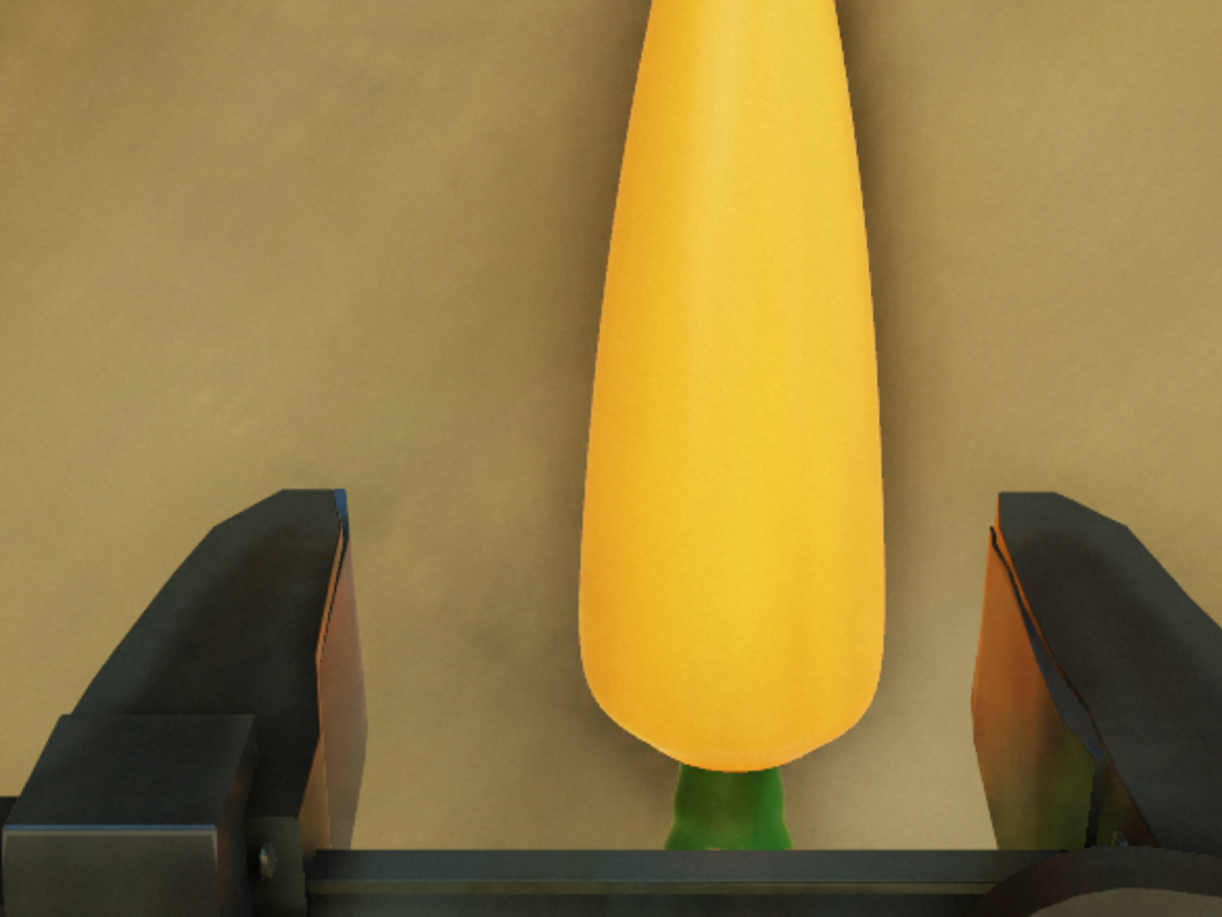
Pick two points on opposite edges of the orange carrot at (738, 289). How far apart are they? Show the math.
Real size ≈ 2.5 cm
Endpoints: (603, 289), (870, 289)
Apparent size = 870 - 603 = 267 px
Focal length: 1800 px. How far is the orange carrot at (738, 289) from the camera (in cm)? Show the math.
Depth = focal length · real size / apparent size = 1800 · 2.5 / 267 = 16.9 cm
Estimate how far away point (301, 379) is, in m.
0.19
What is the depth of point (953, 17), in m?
0.17
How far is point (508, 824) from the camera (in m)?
0.21
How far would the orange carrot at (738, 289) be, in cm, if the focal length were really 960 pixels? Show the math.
Depth = focal length · real size / apparent size = 960 · 2.5 / 267 = 9.0 cm
